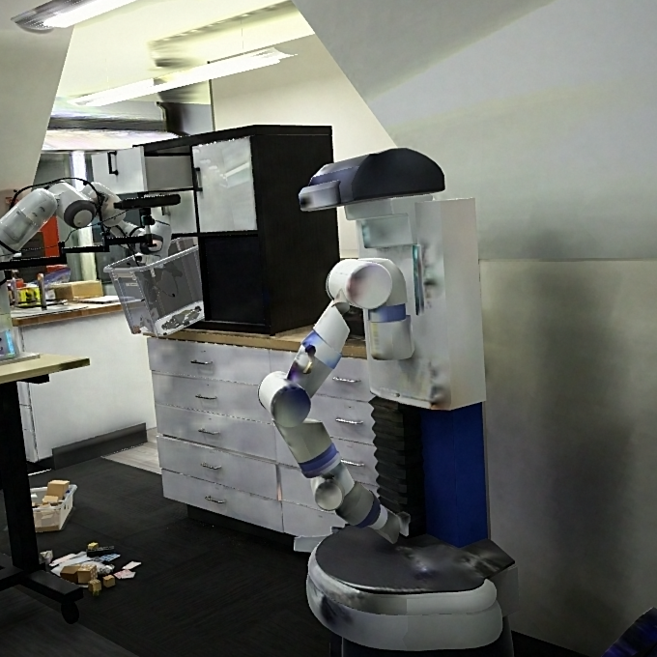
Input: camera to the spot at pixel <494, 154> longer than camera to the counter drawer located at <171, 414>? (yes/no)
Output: No.
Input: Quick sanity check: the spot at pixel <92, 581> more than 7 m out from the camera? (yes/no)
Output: No.
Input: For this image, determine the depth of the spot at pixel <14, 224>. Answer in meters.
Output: About 2.79 m from the camera.
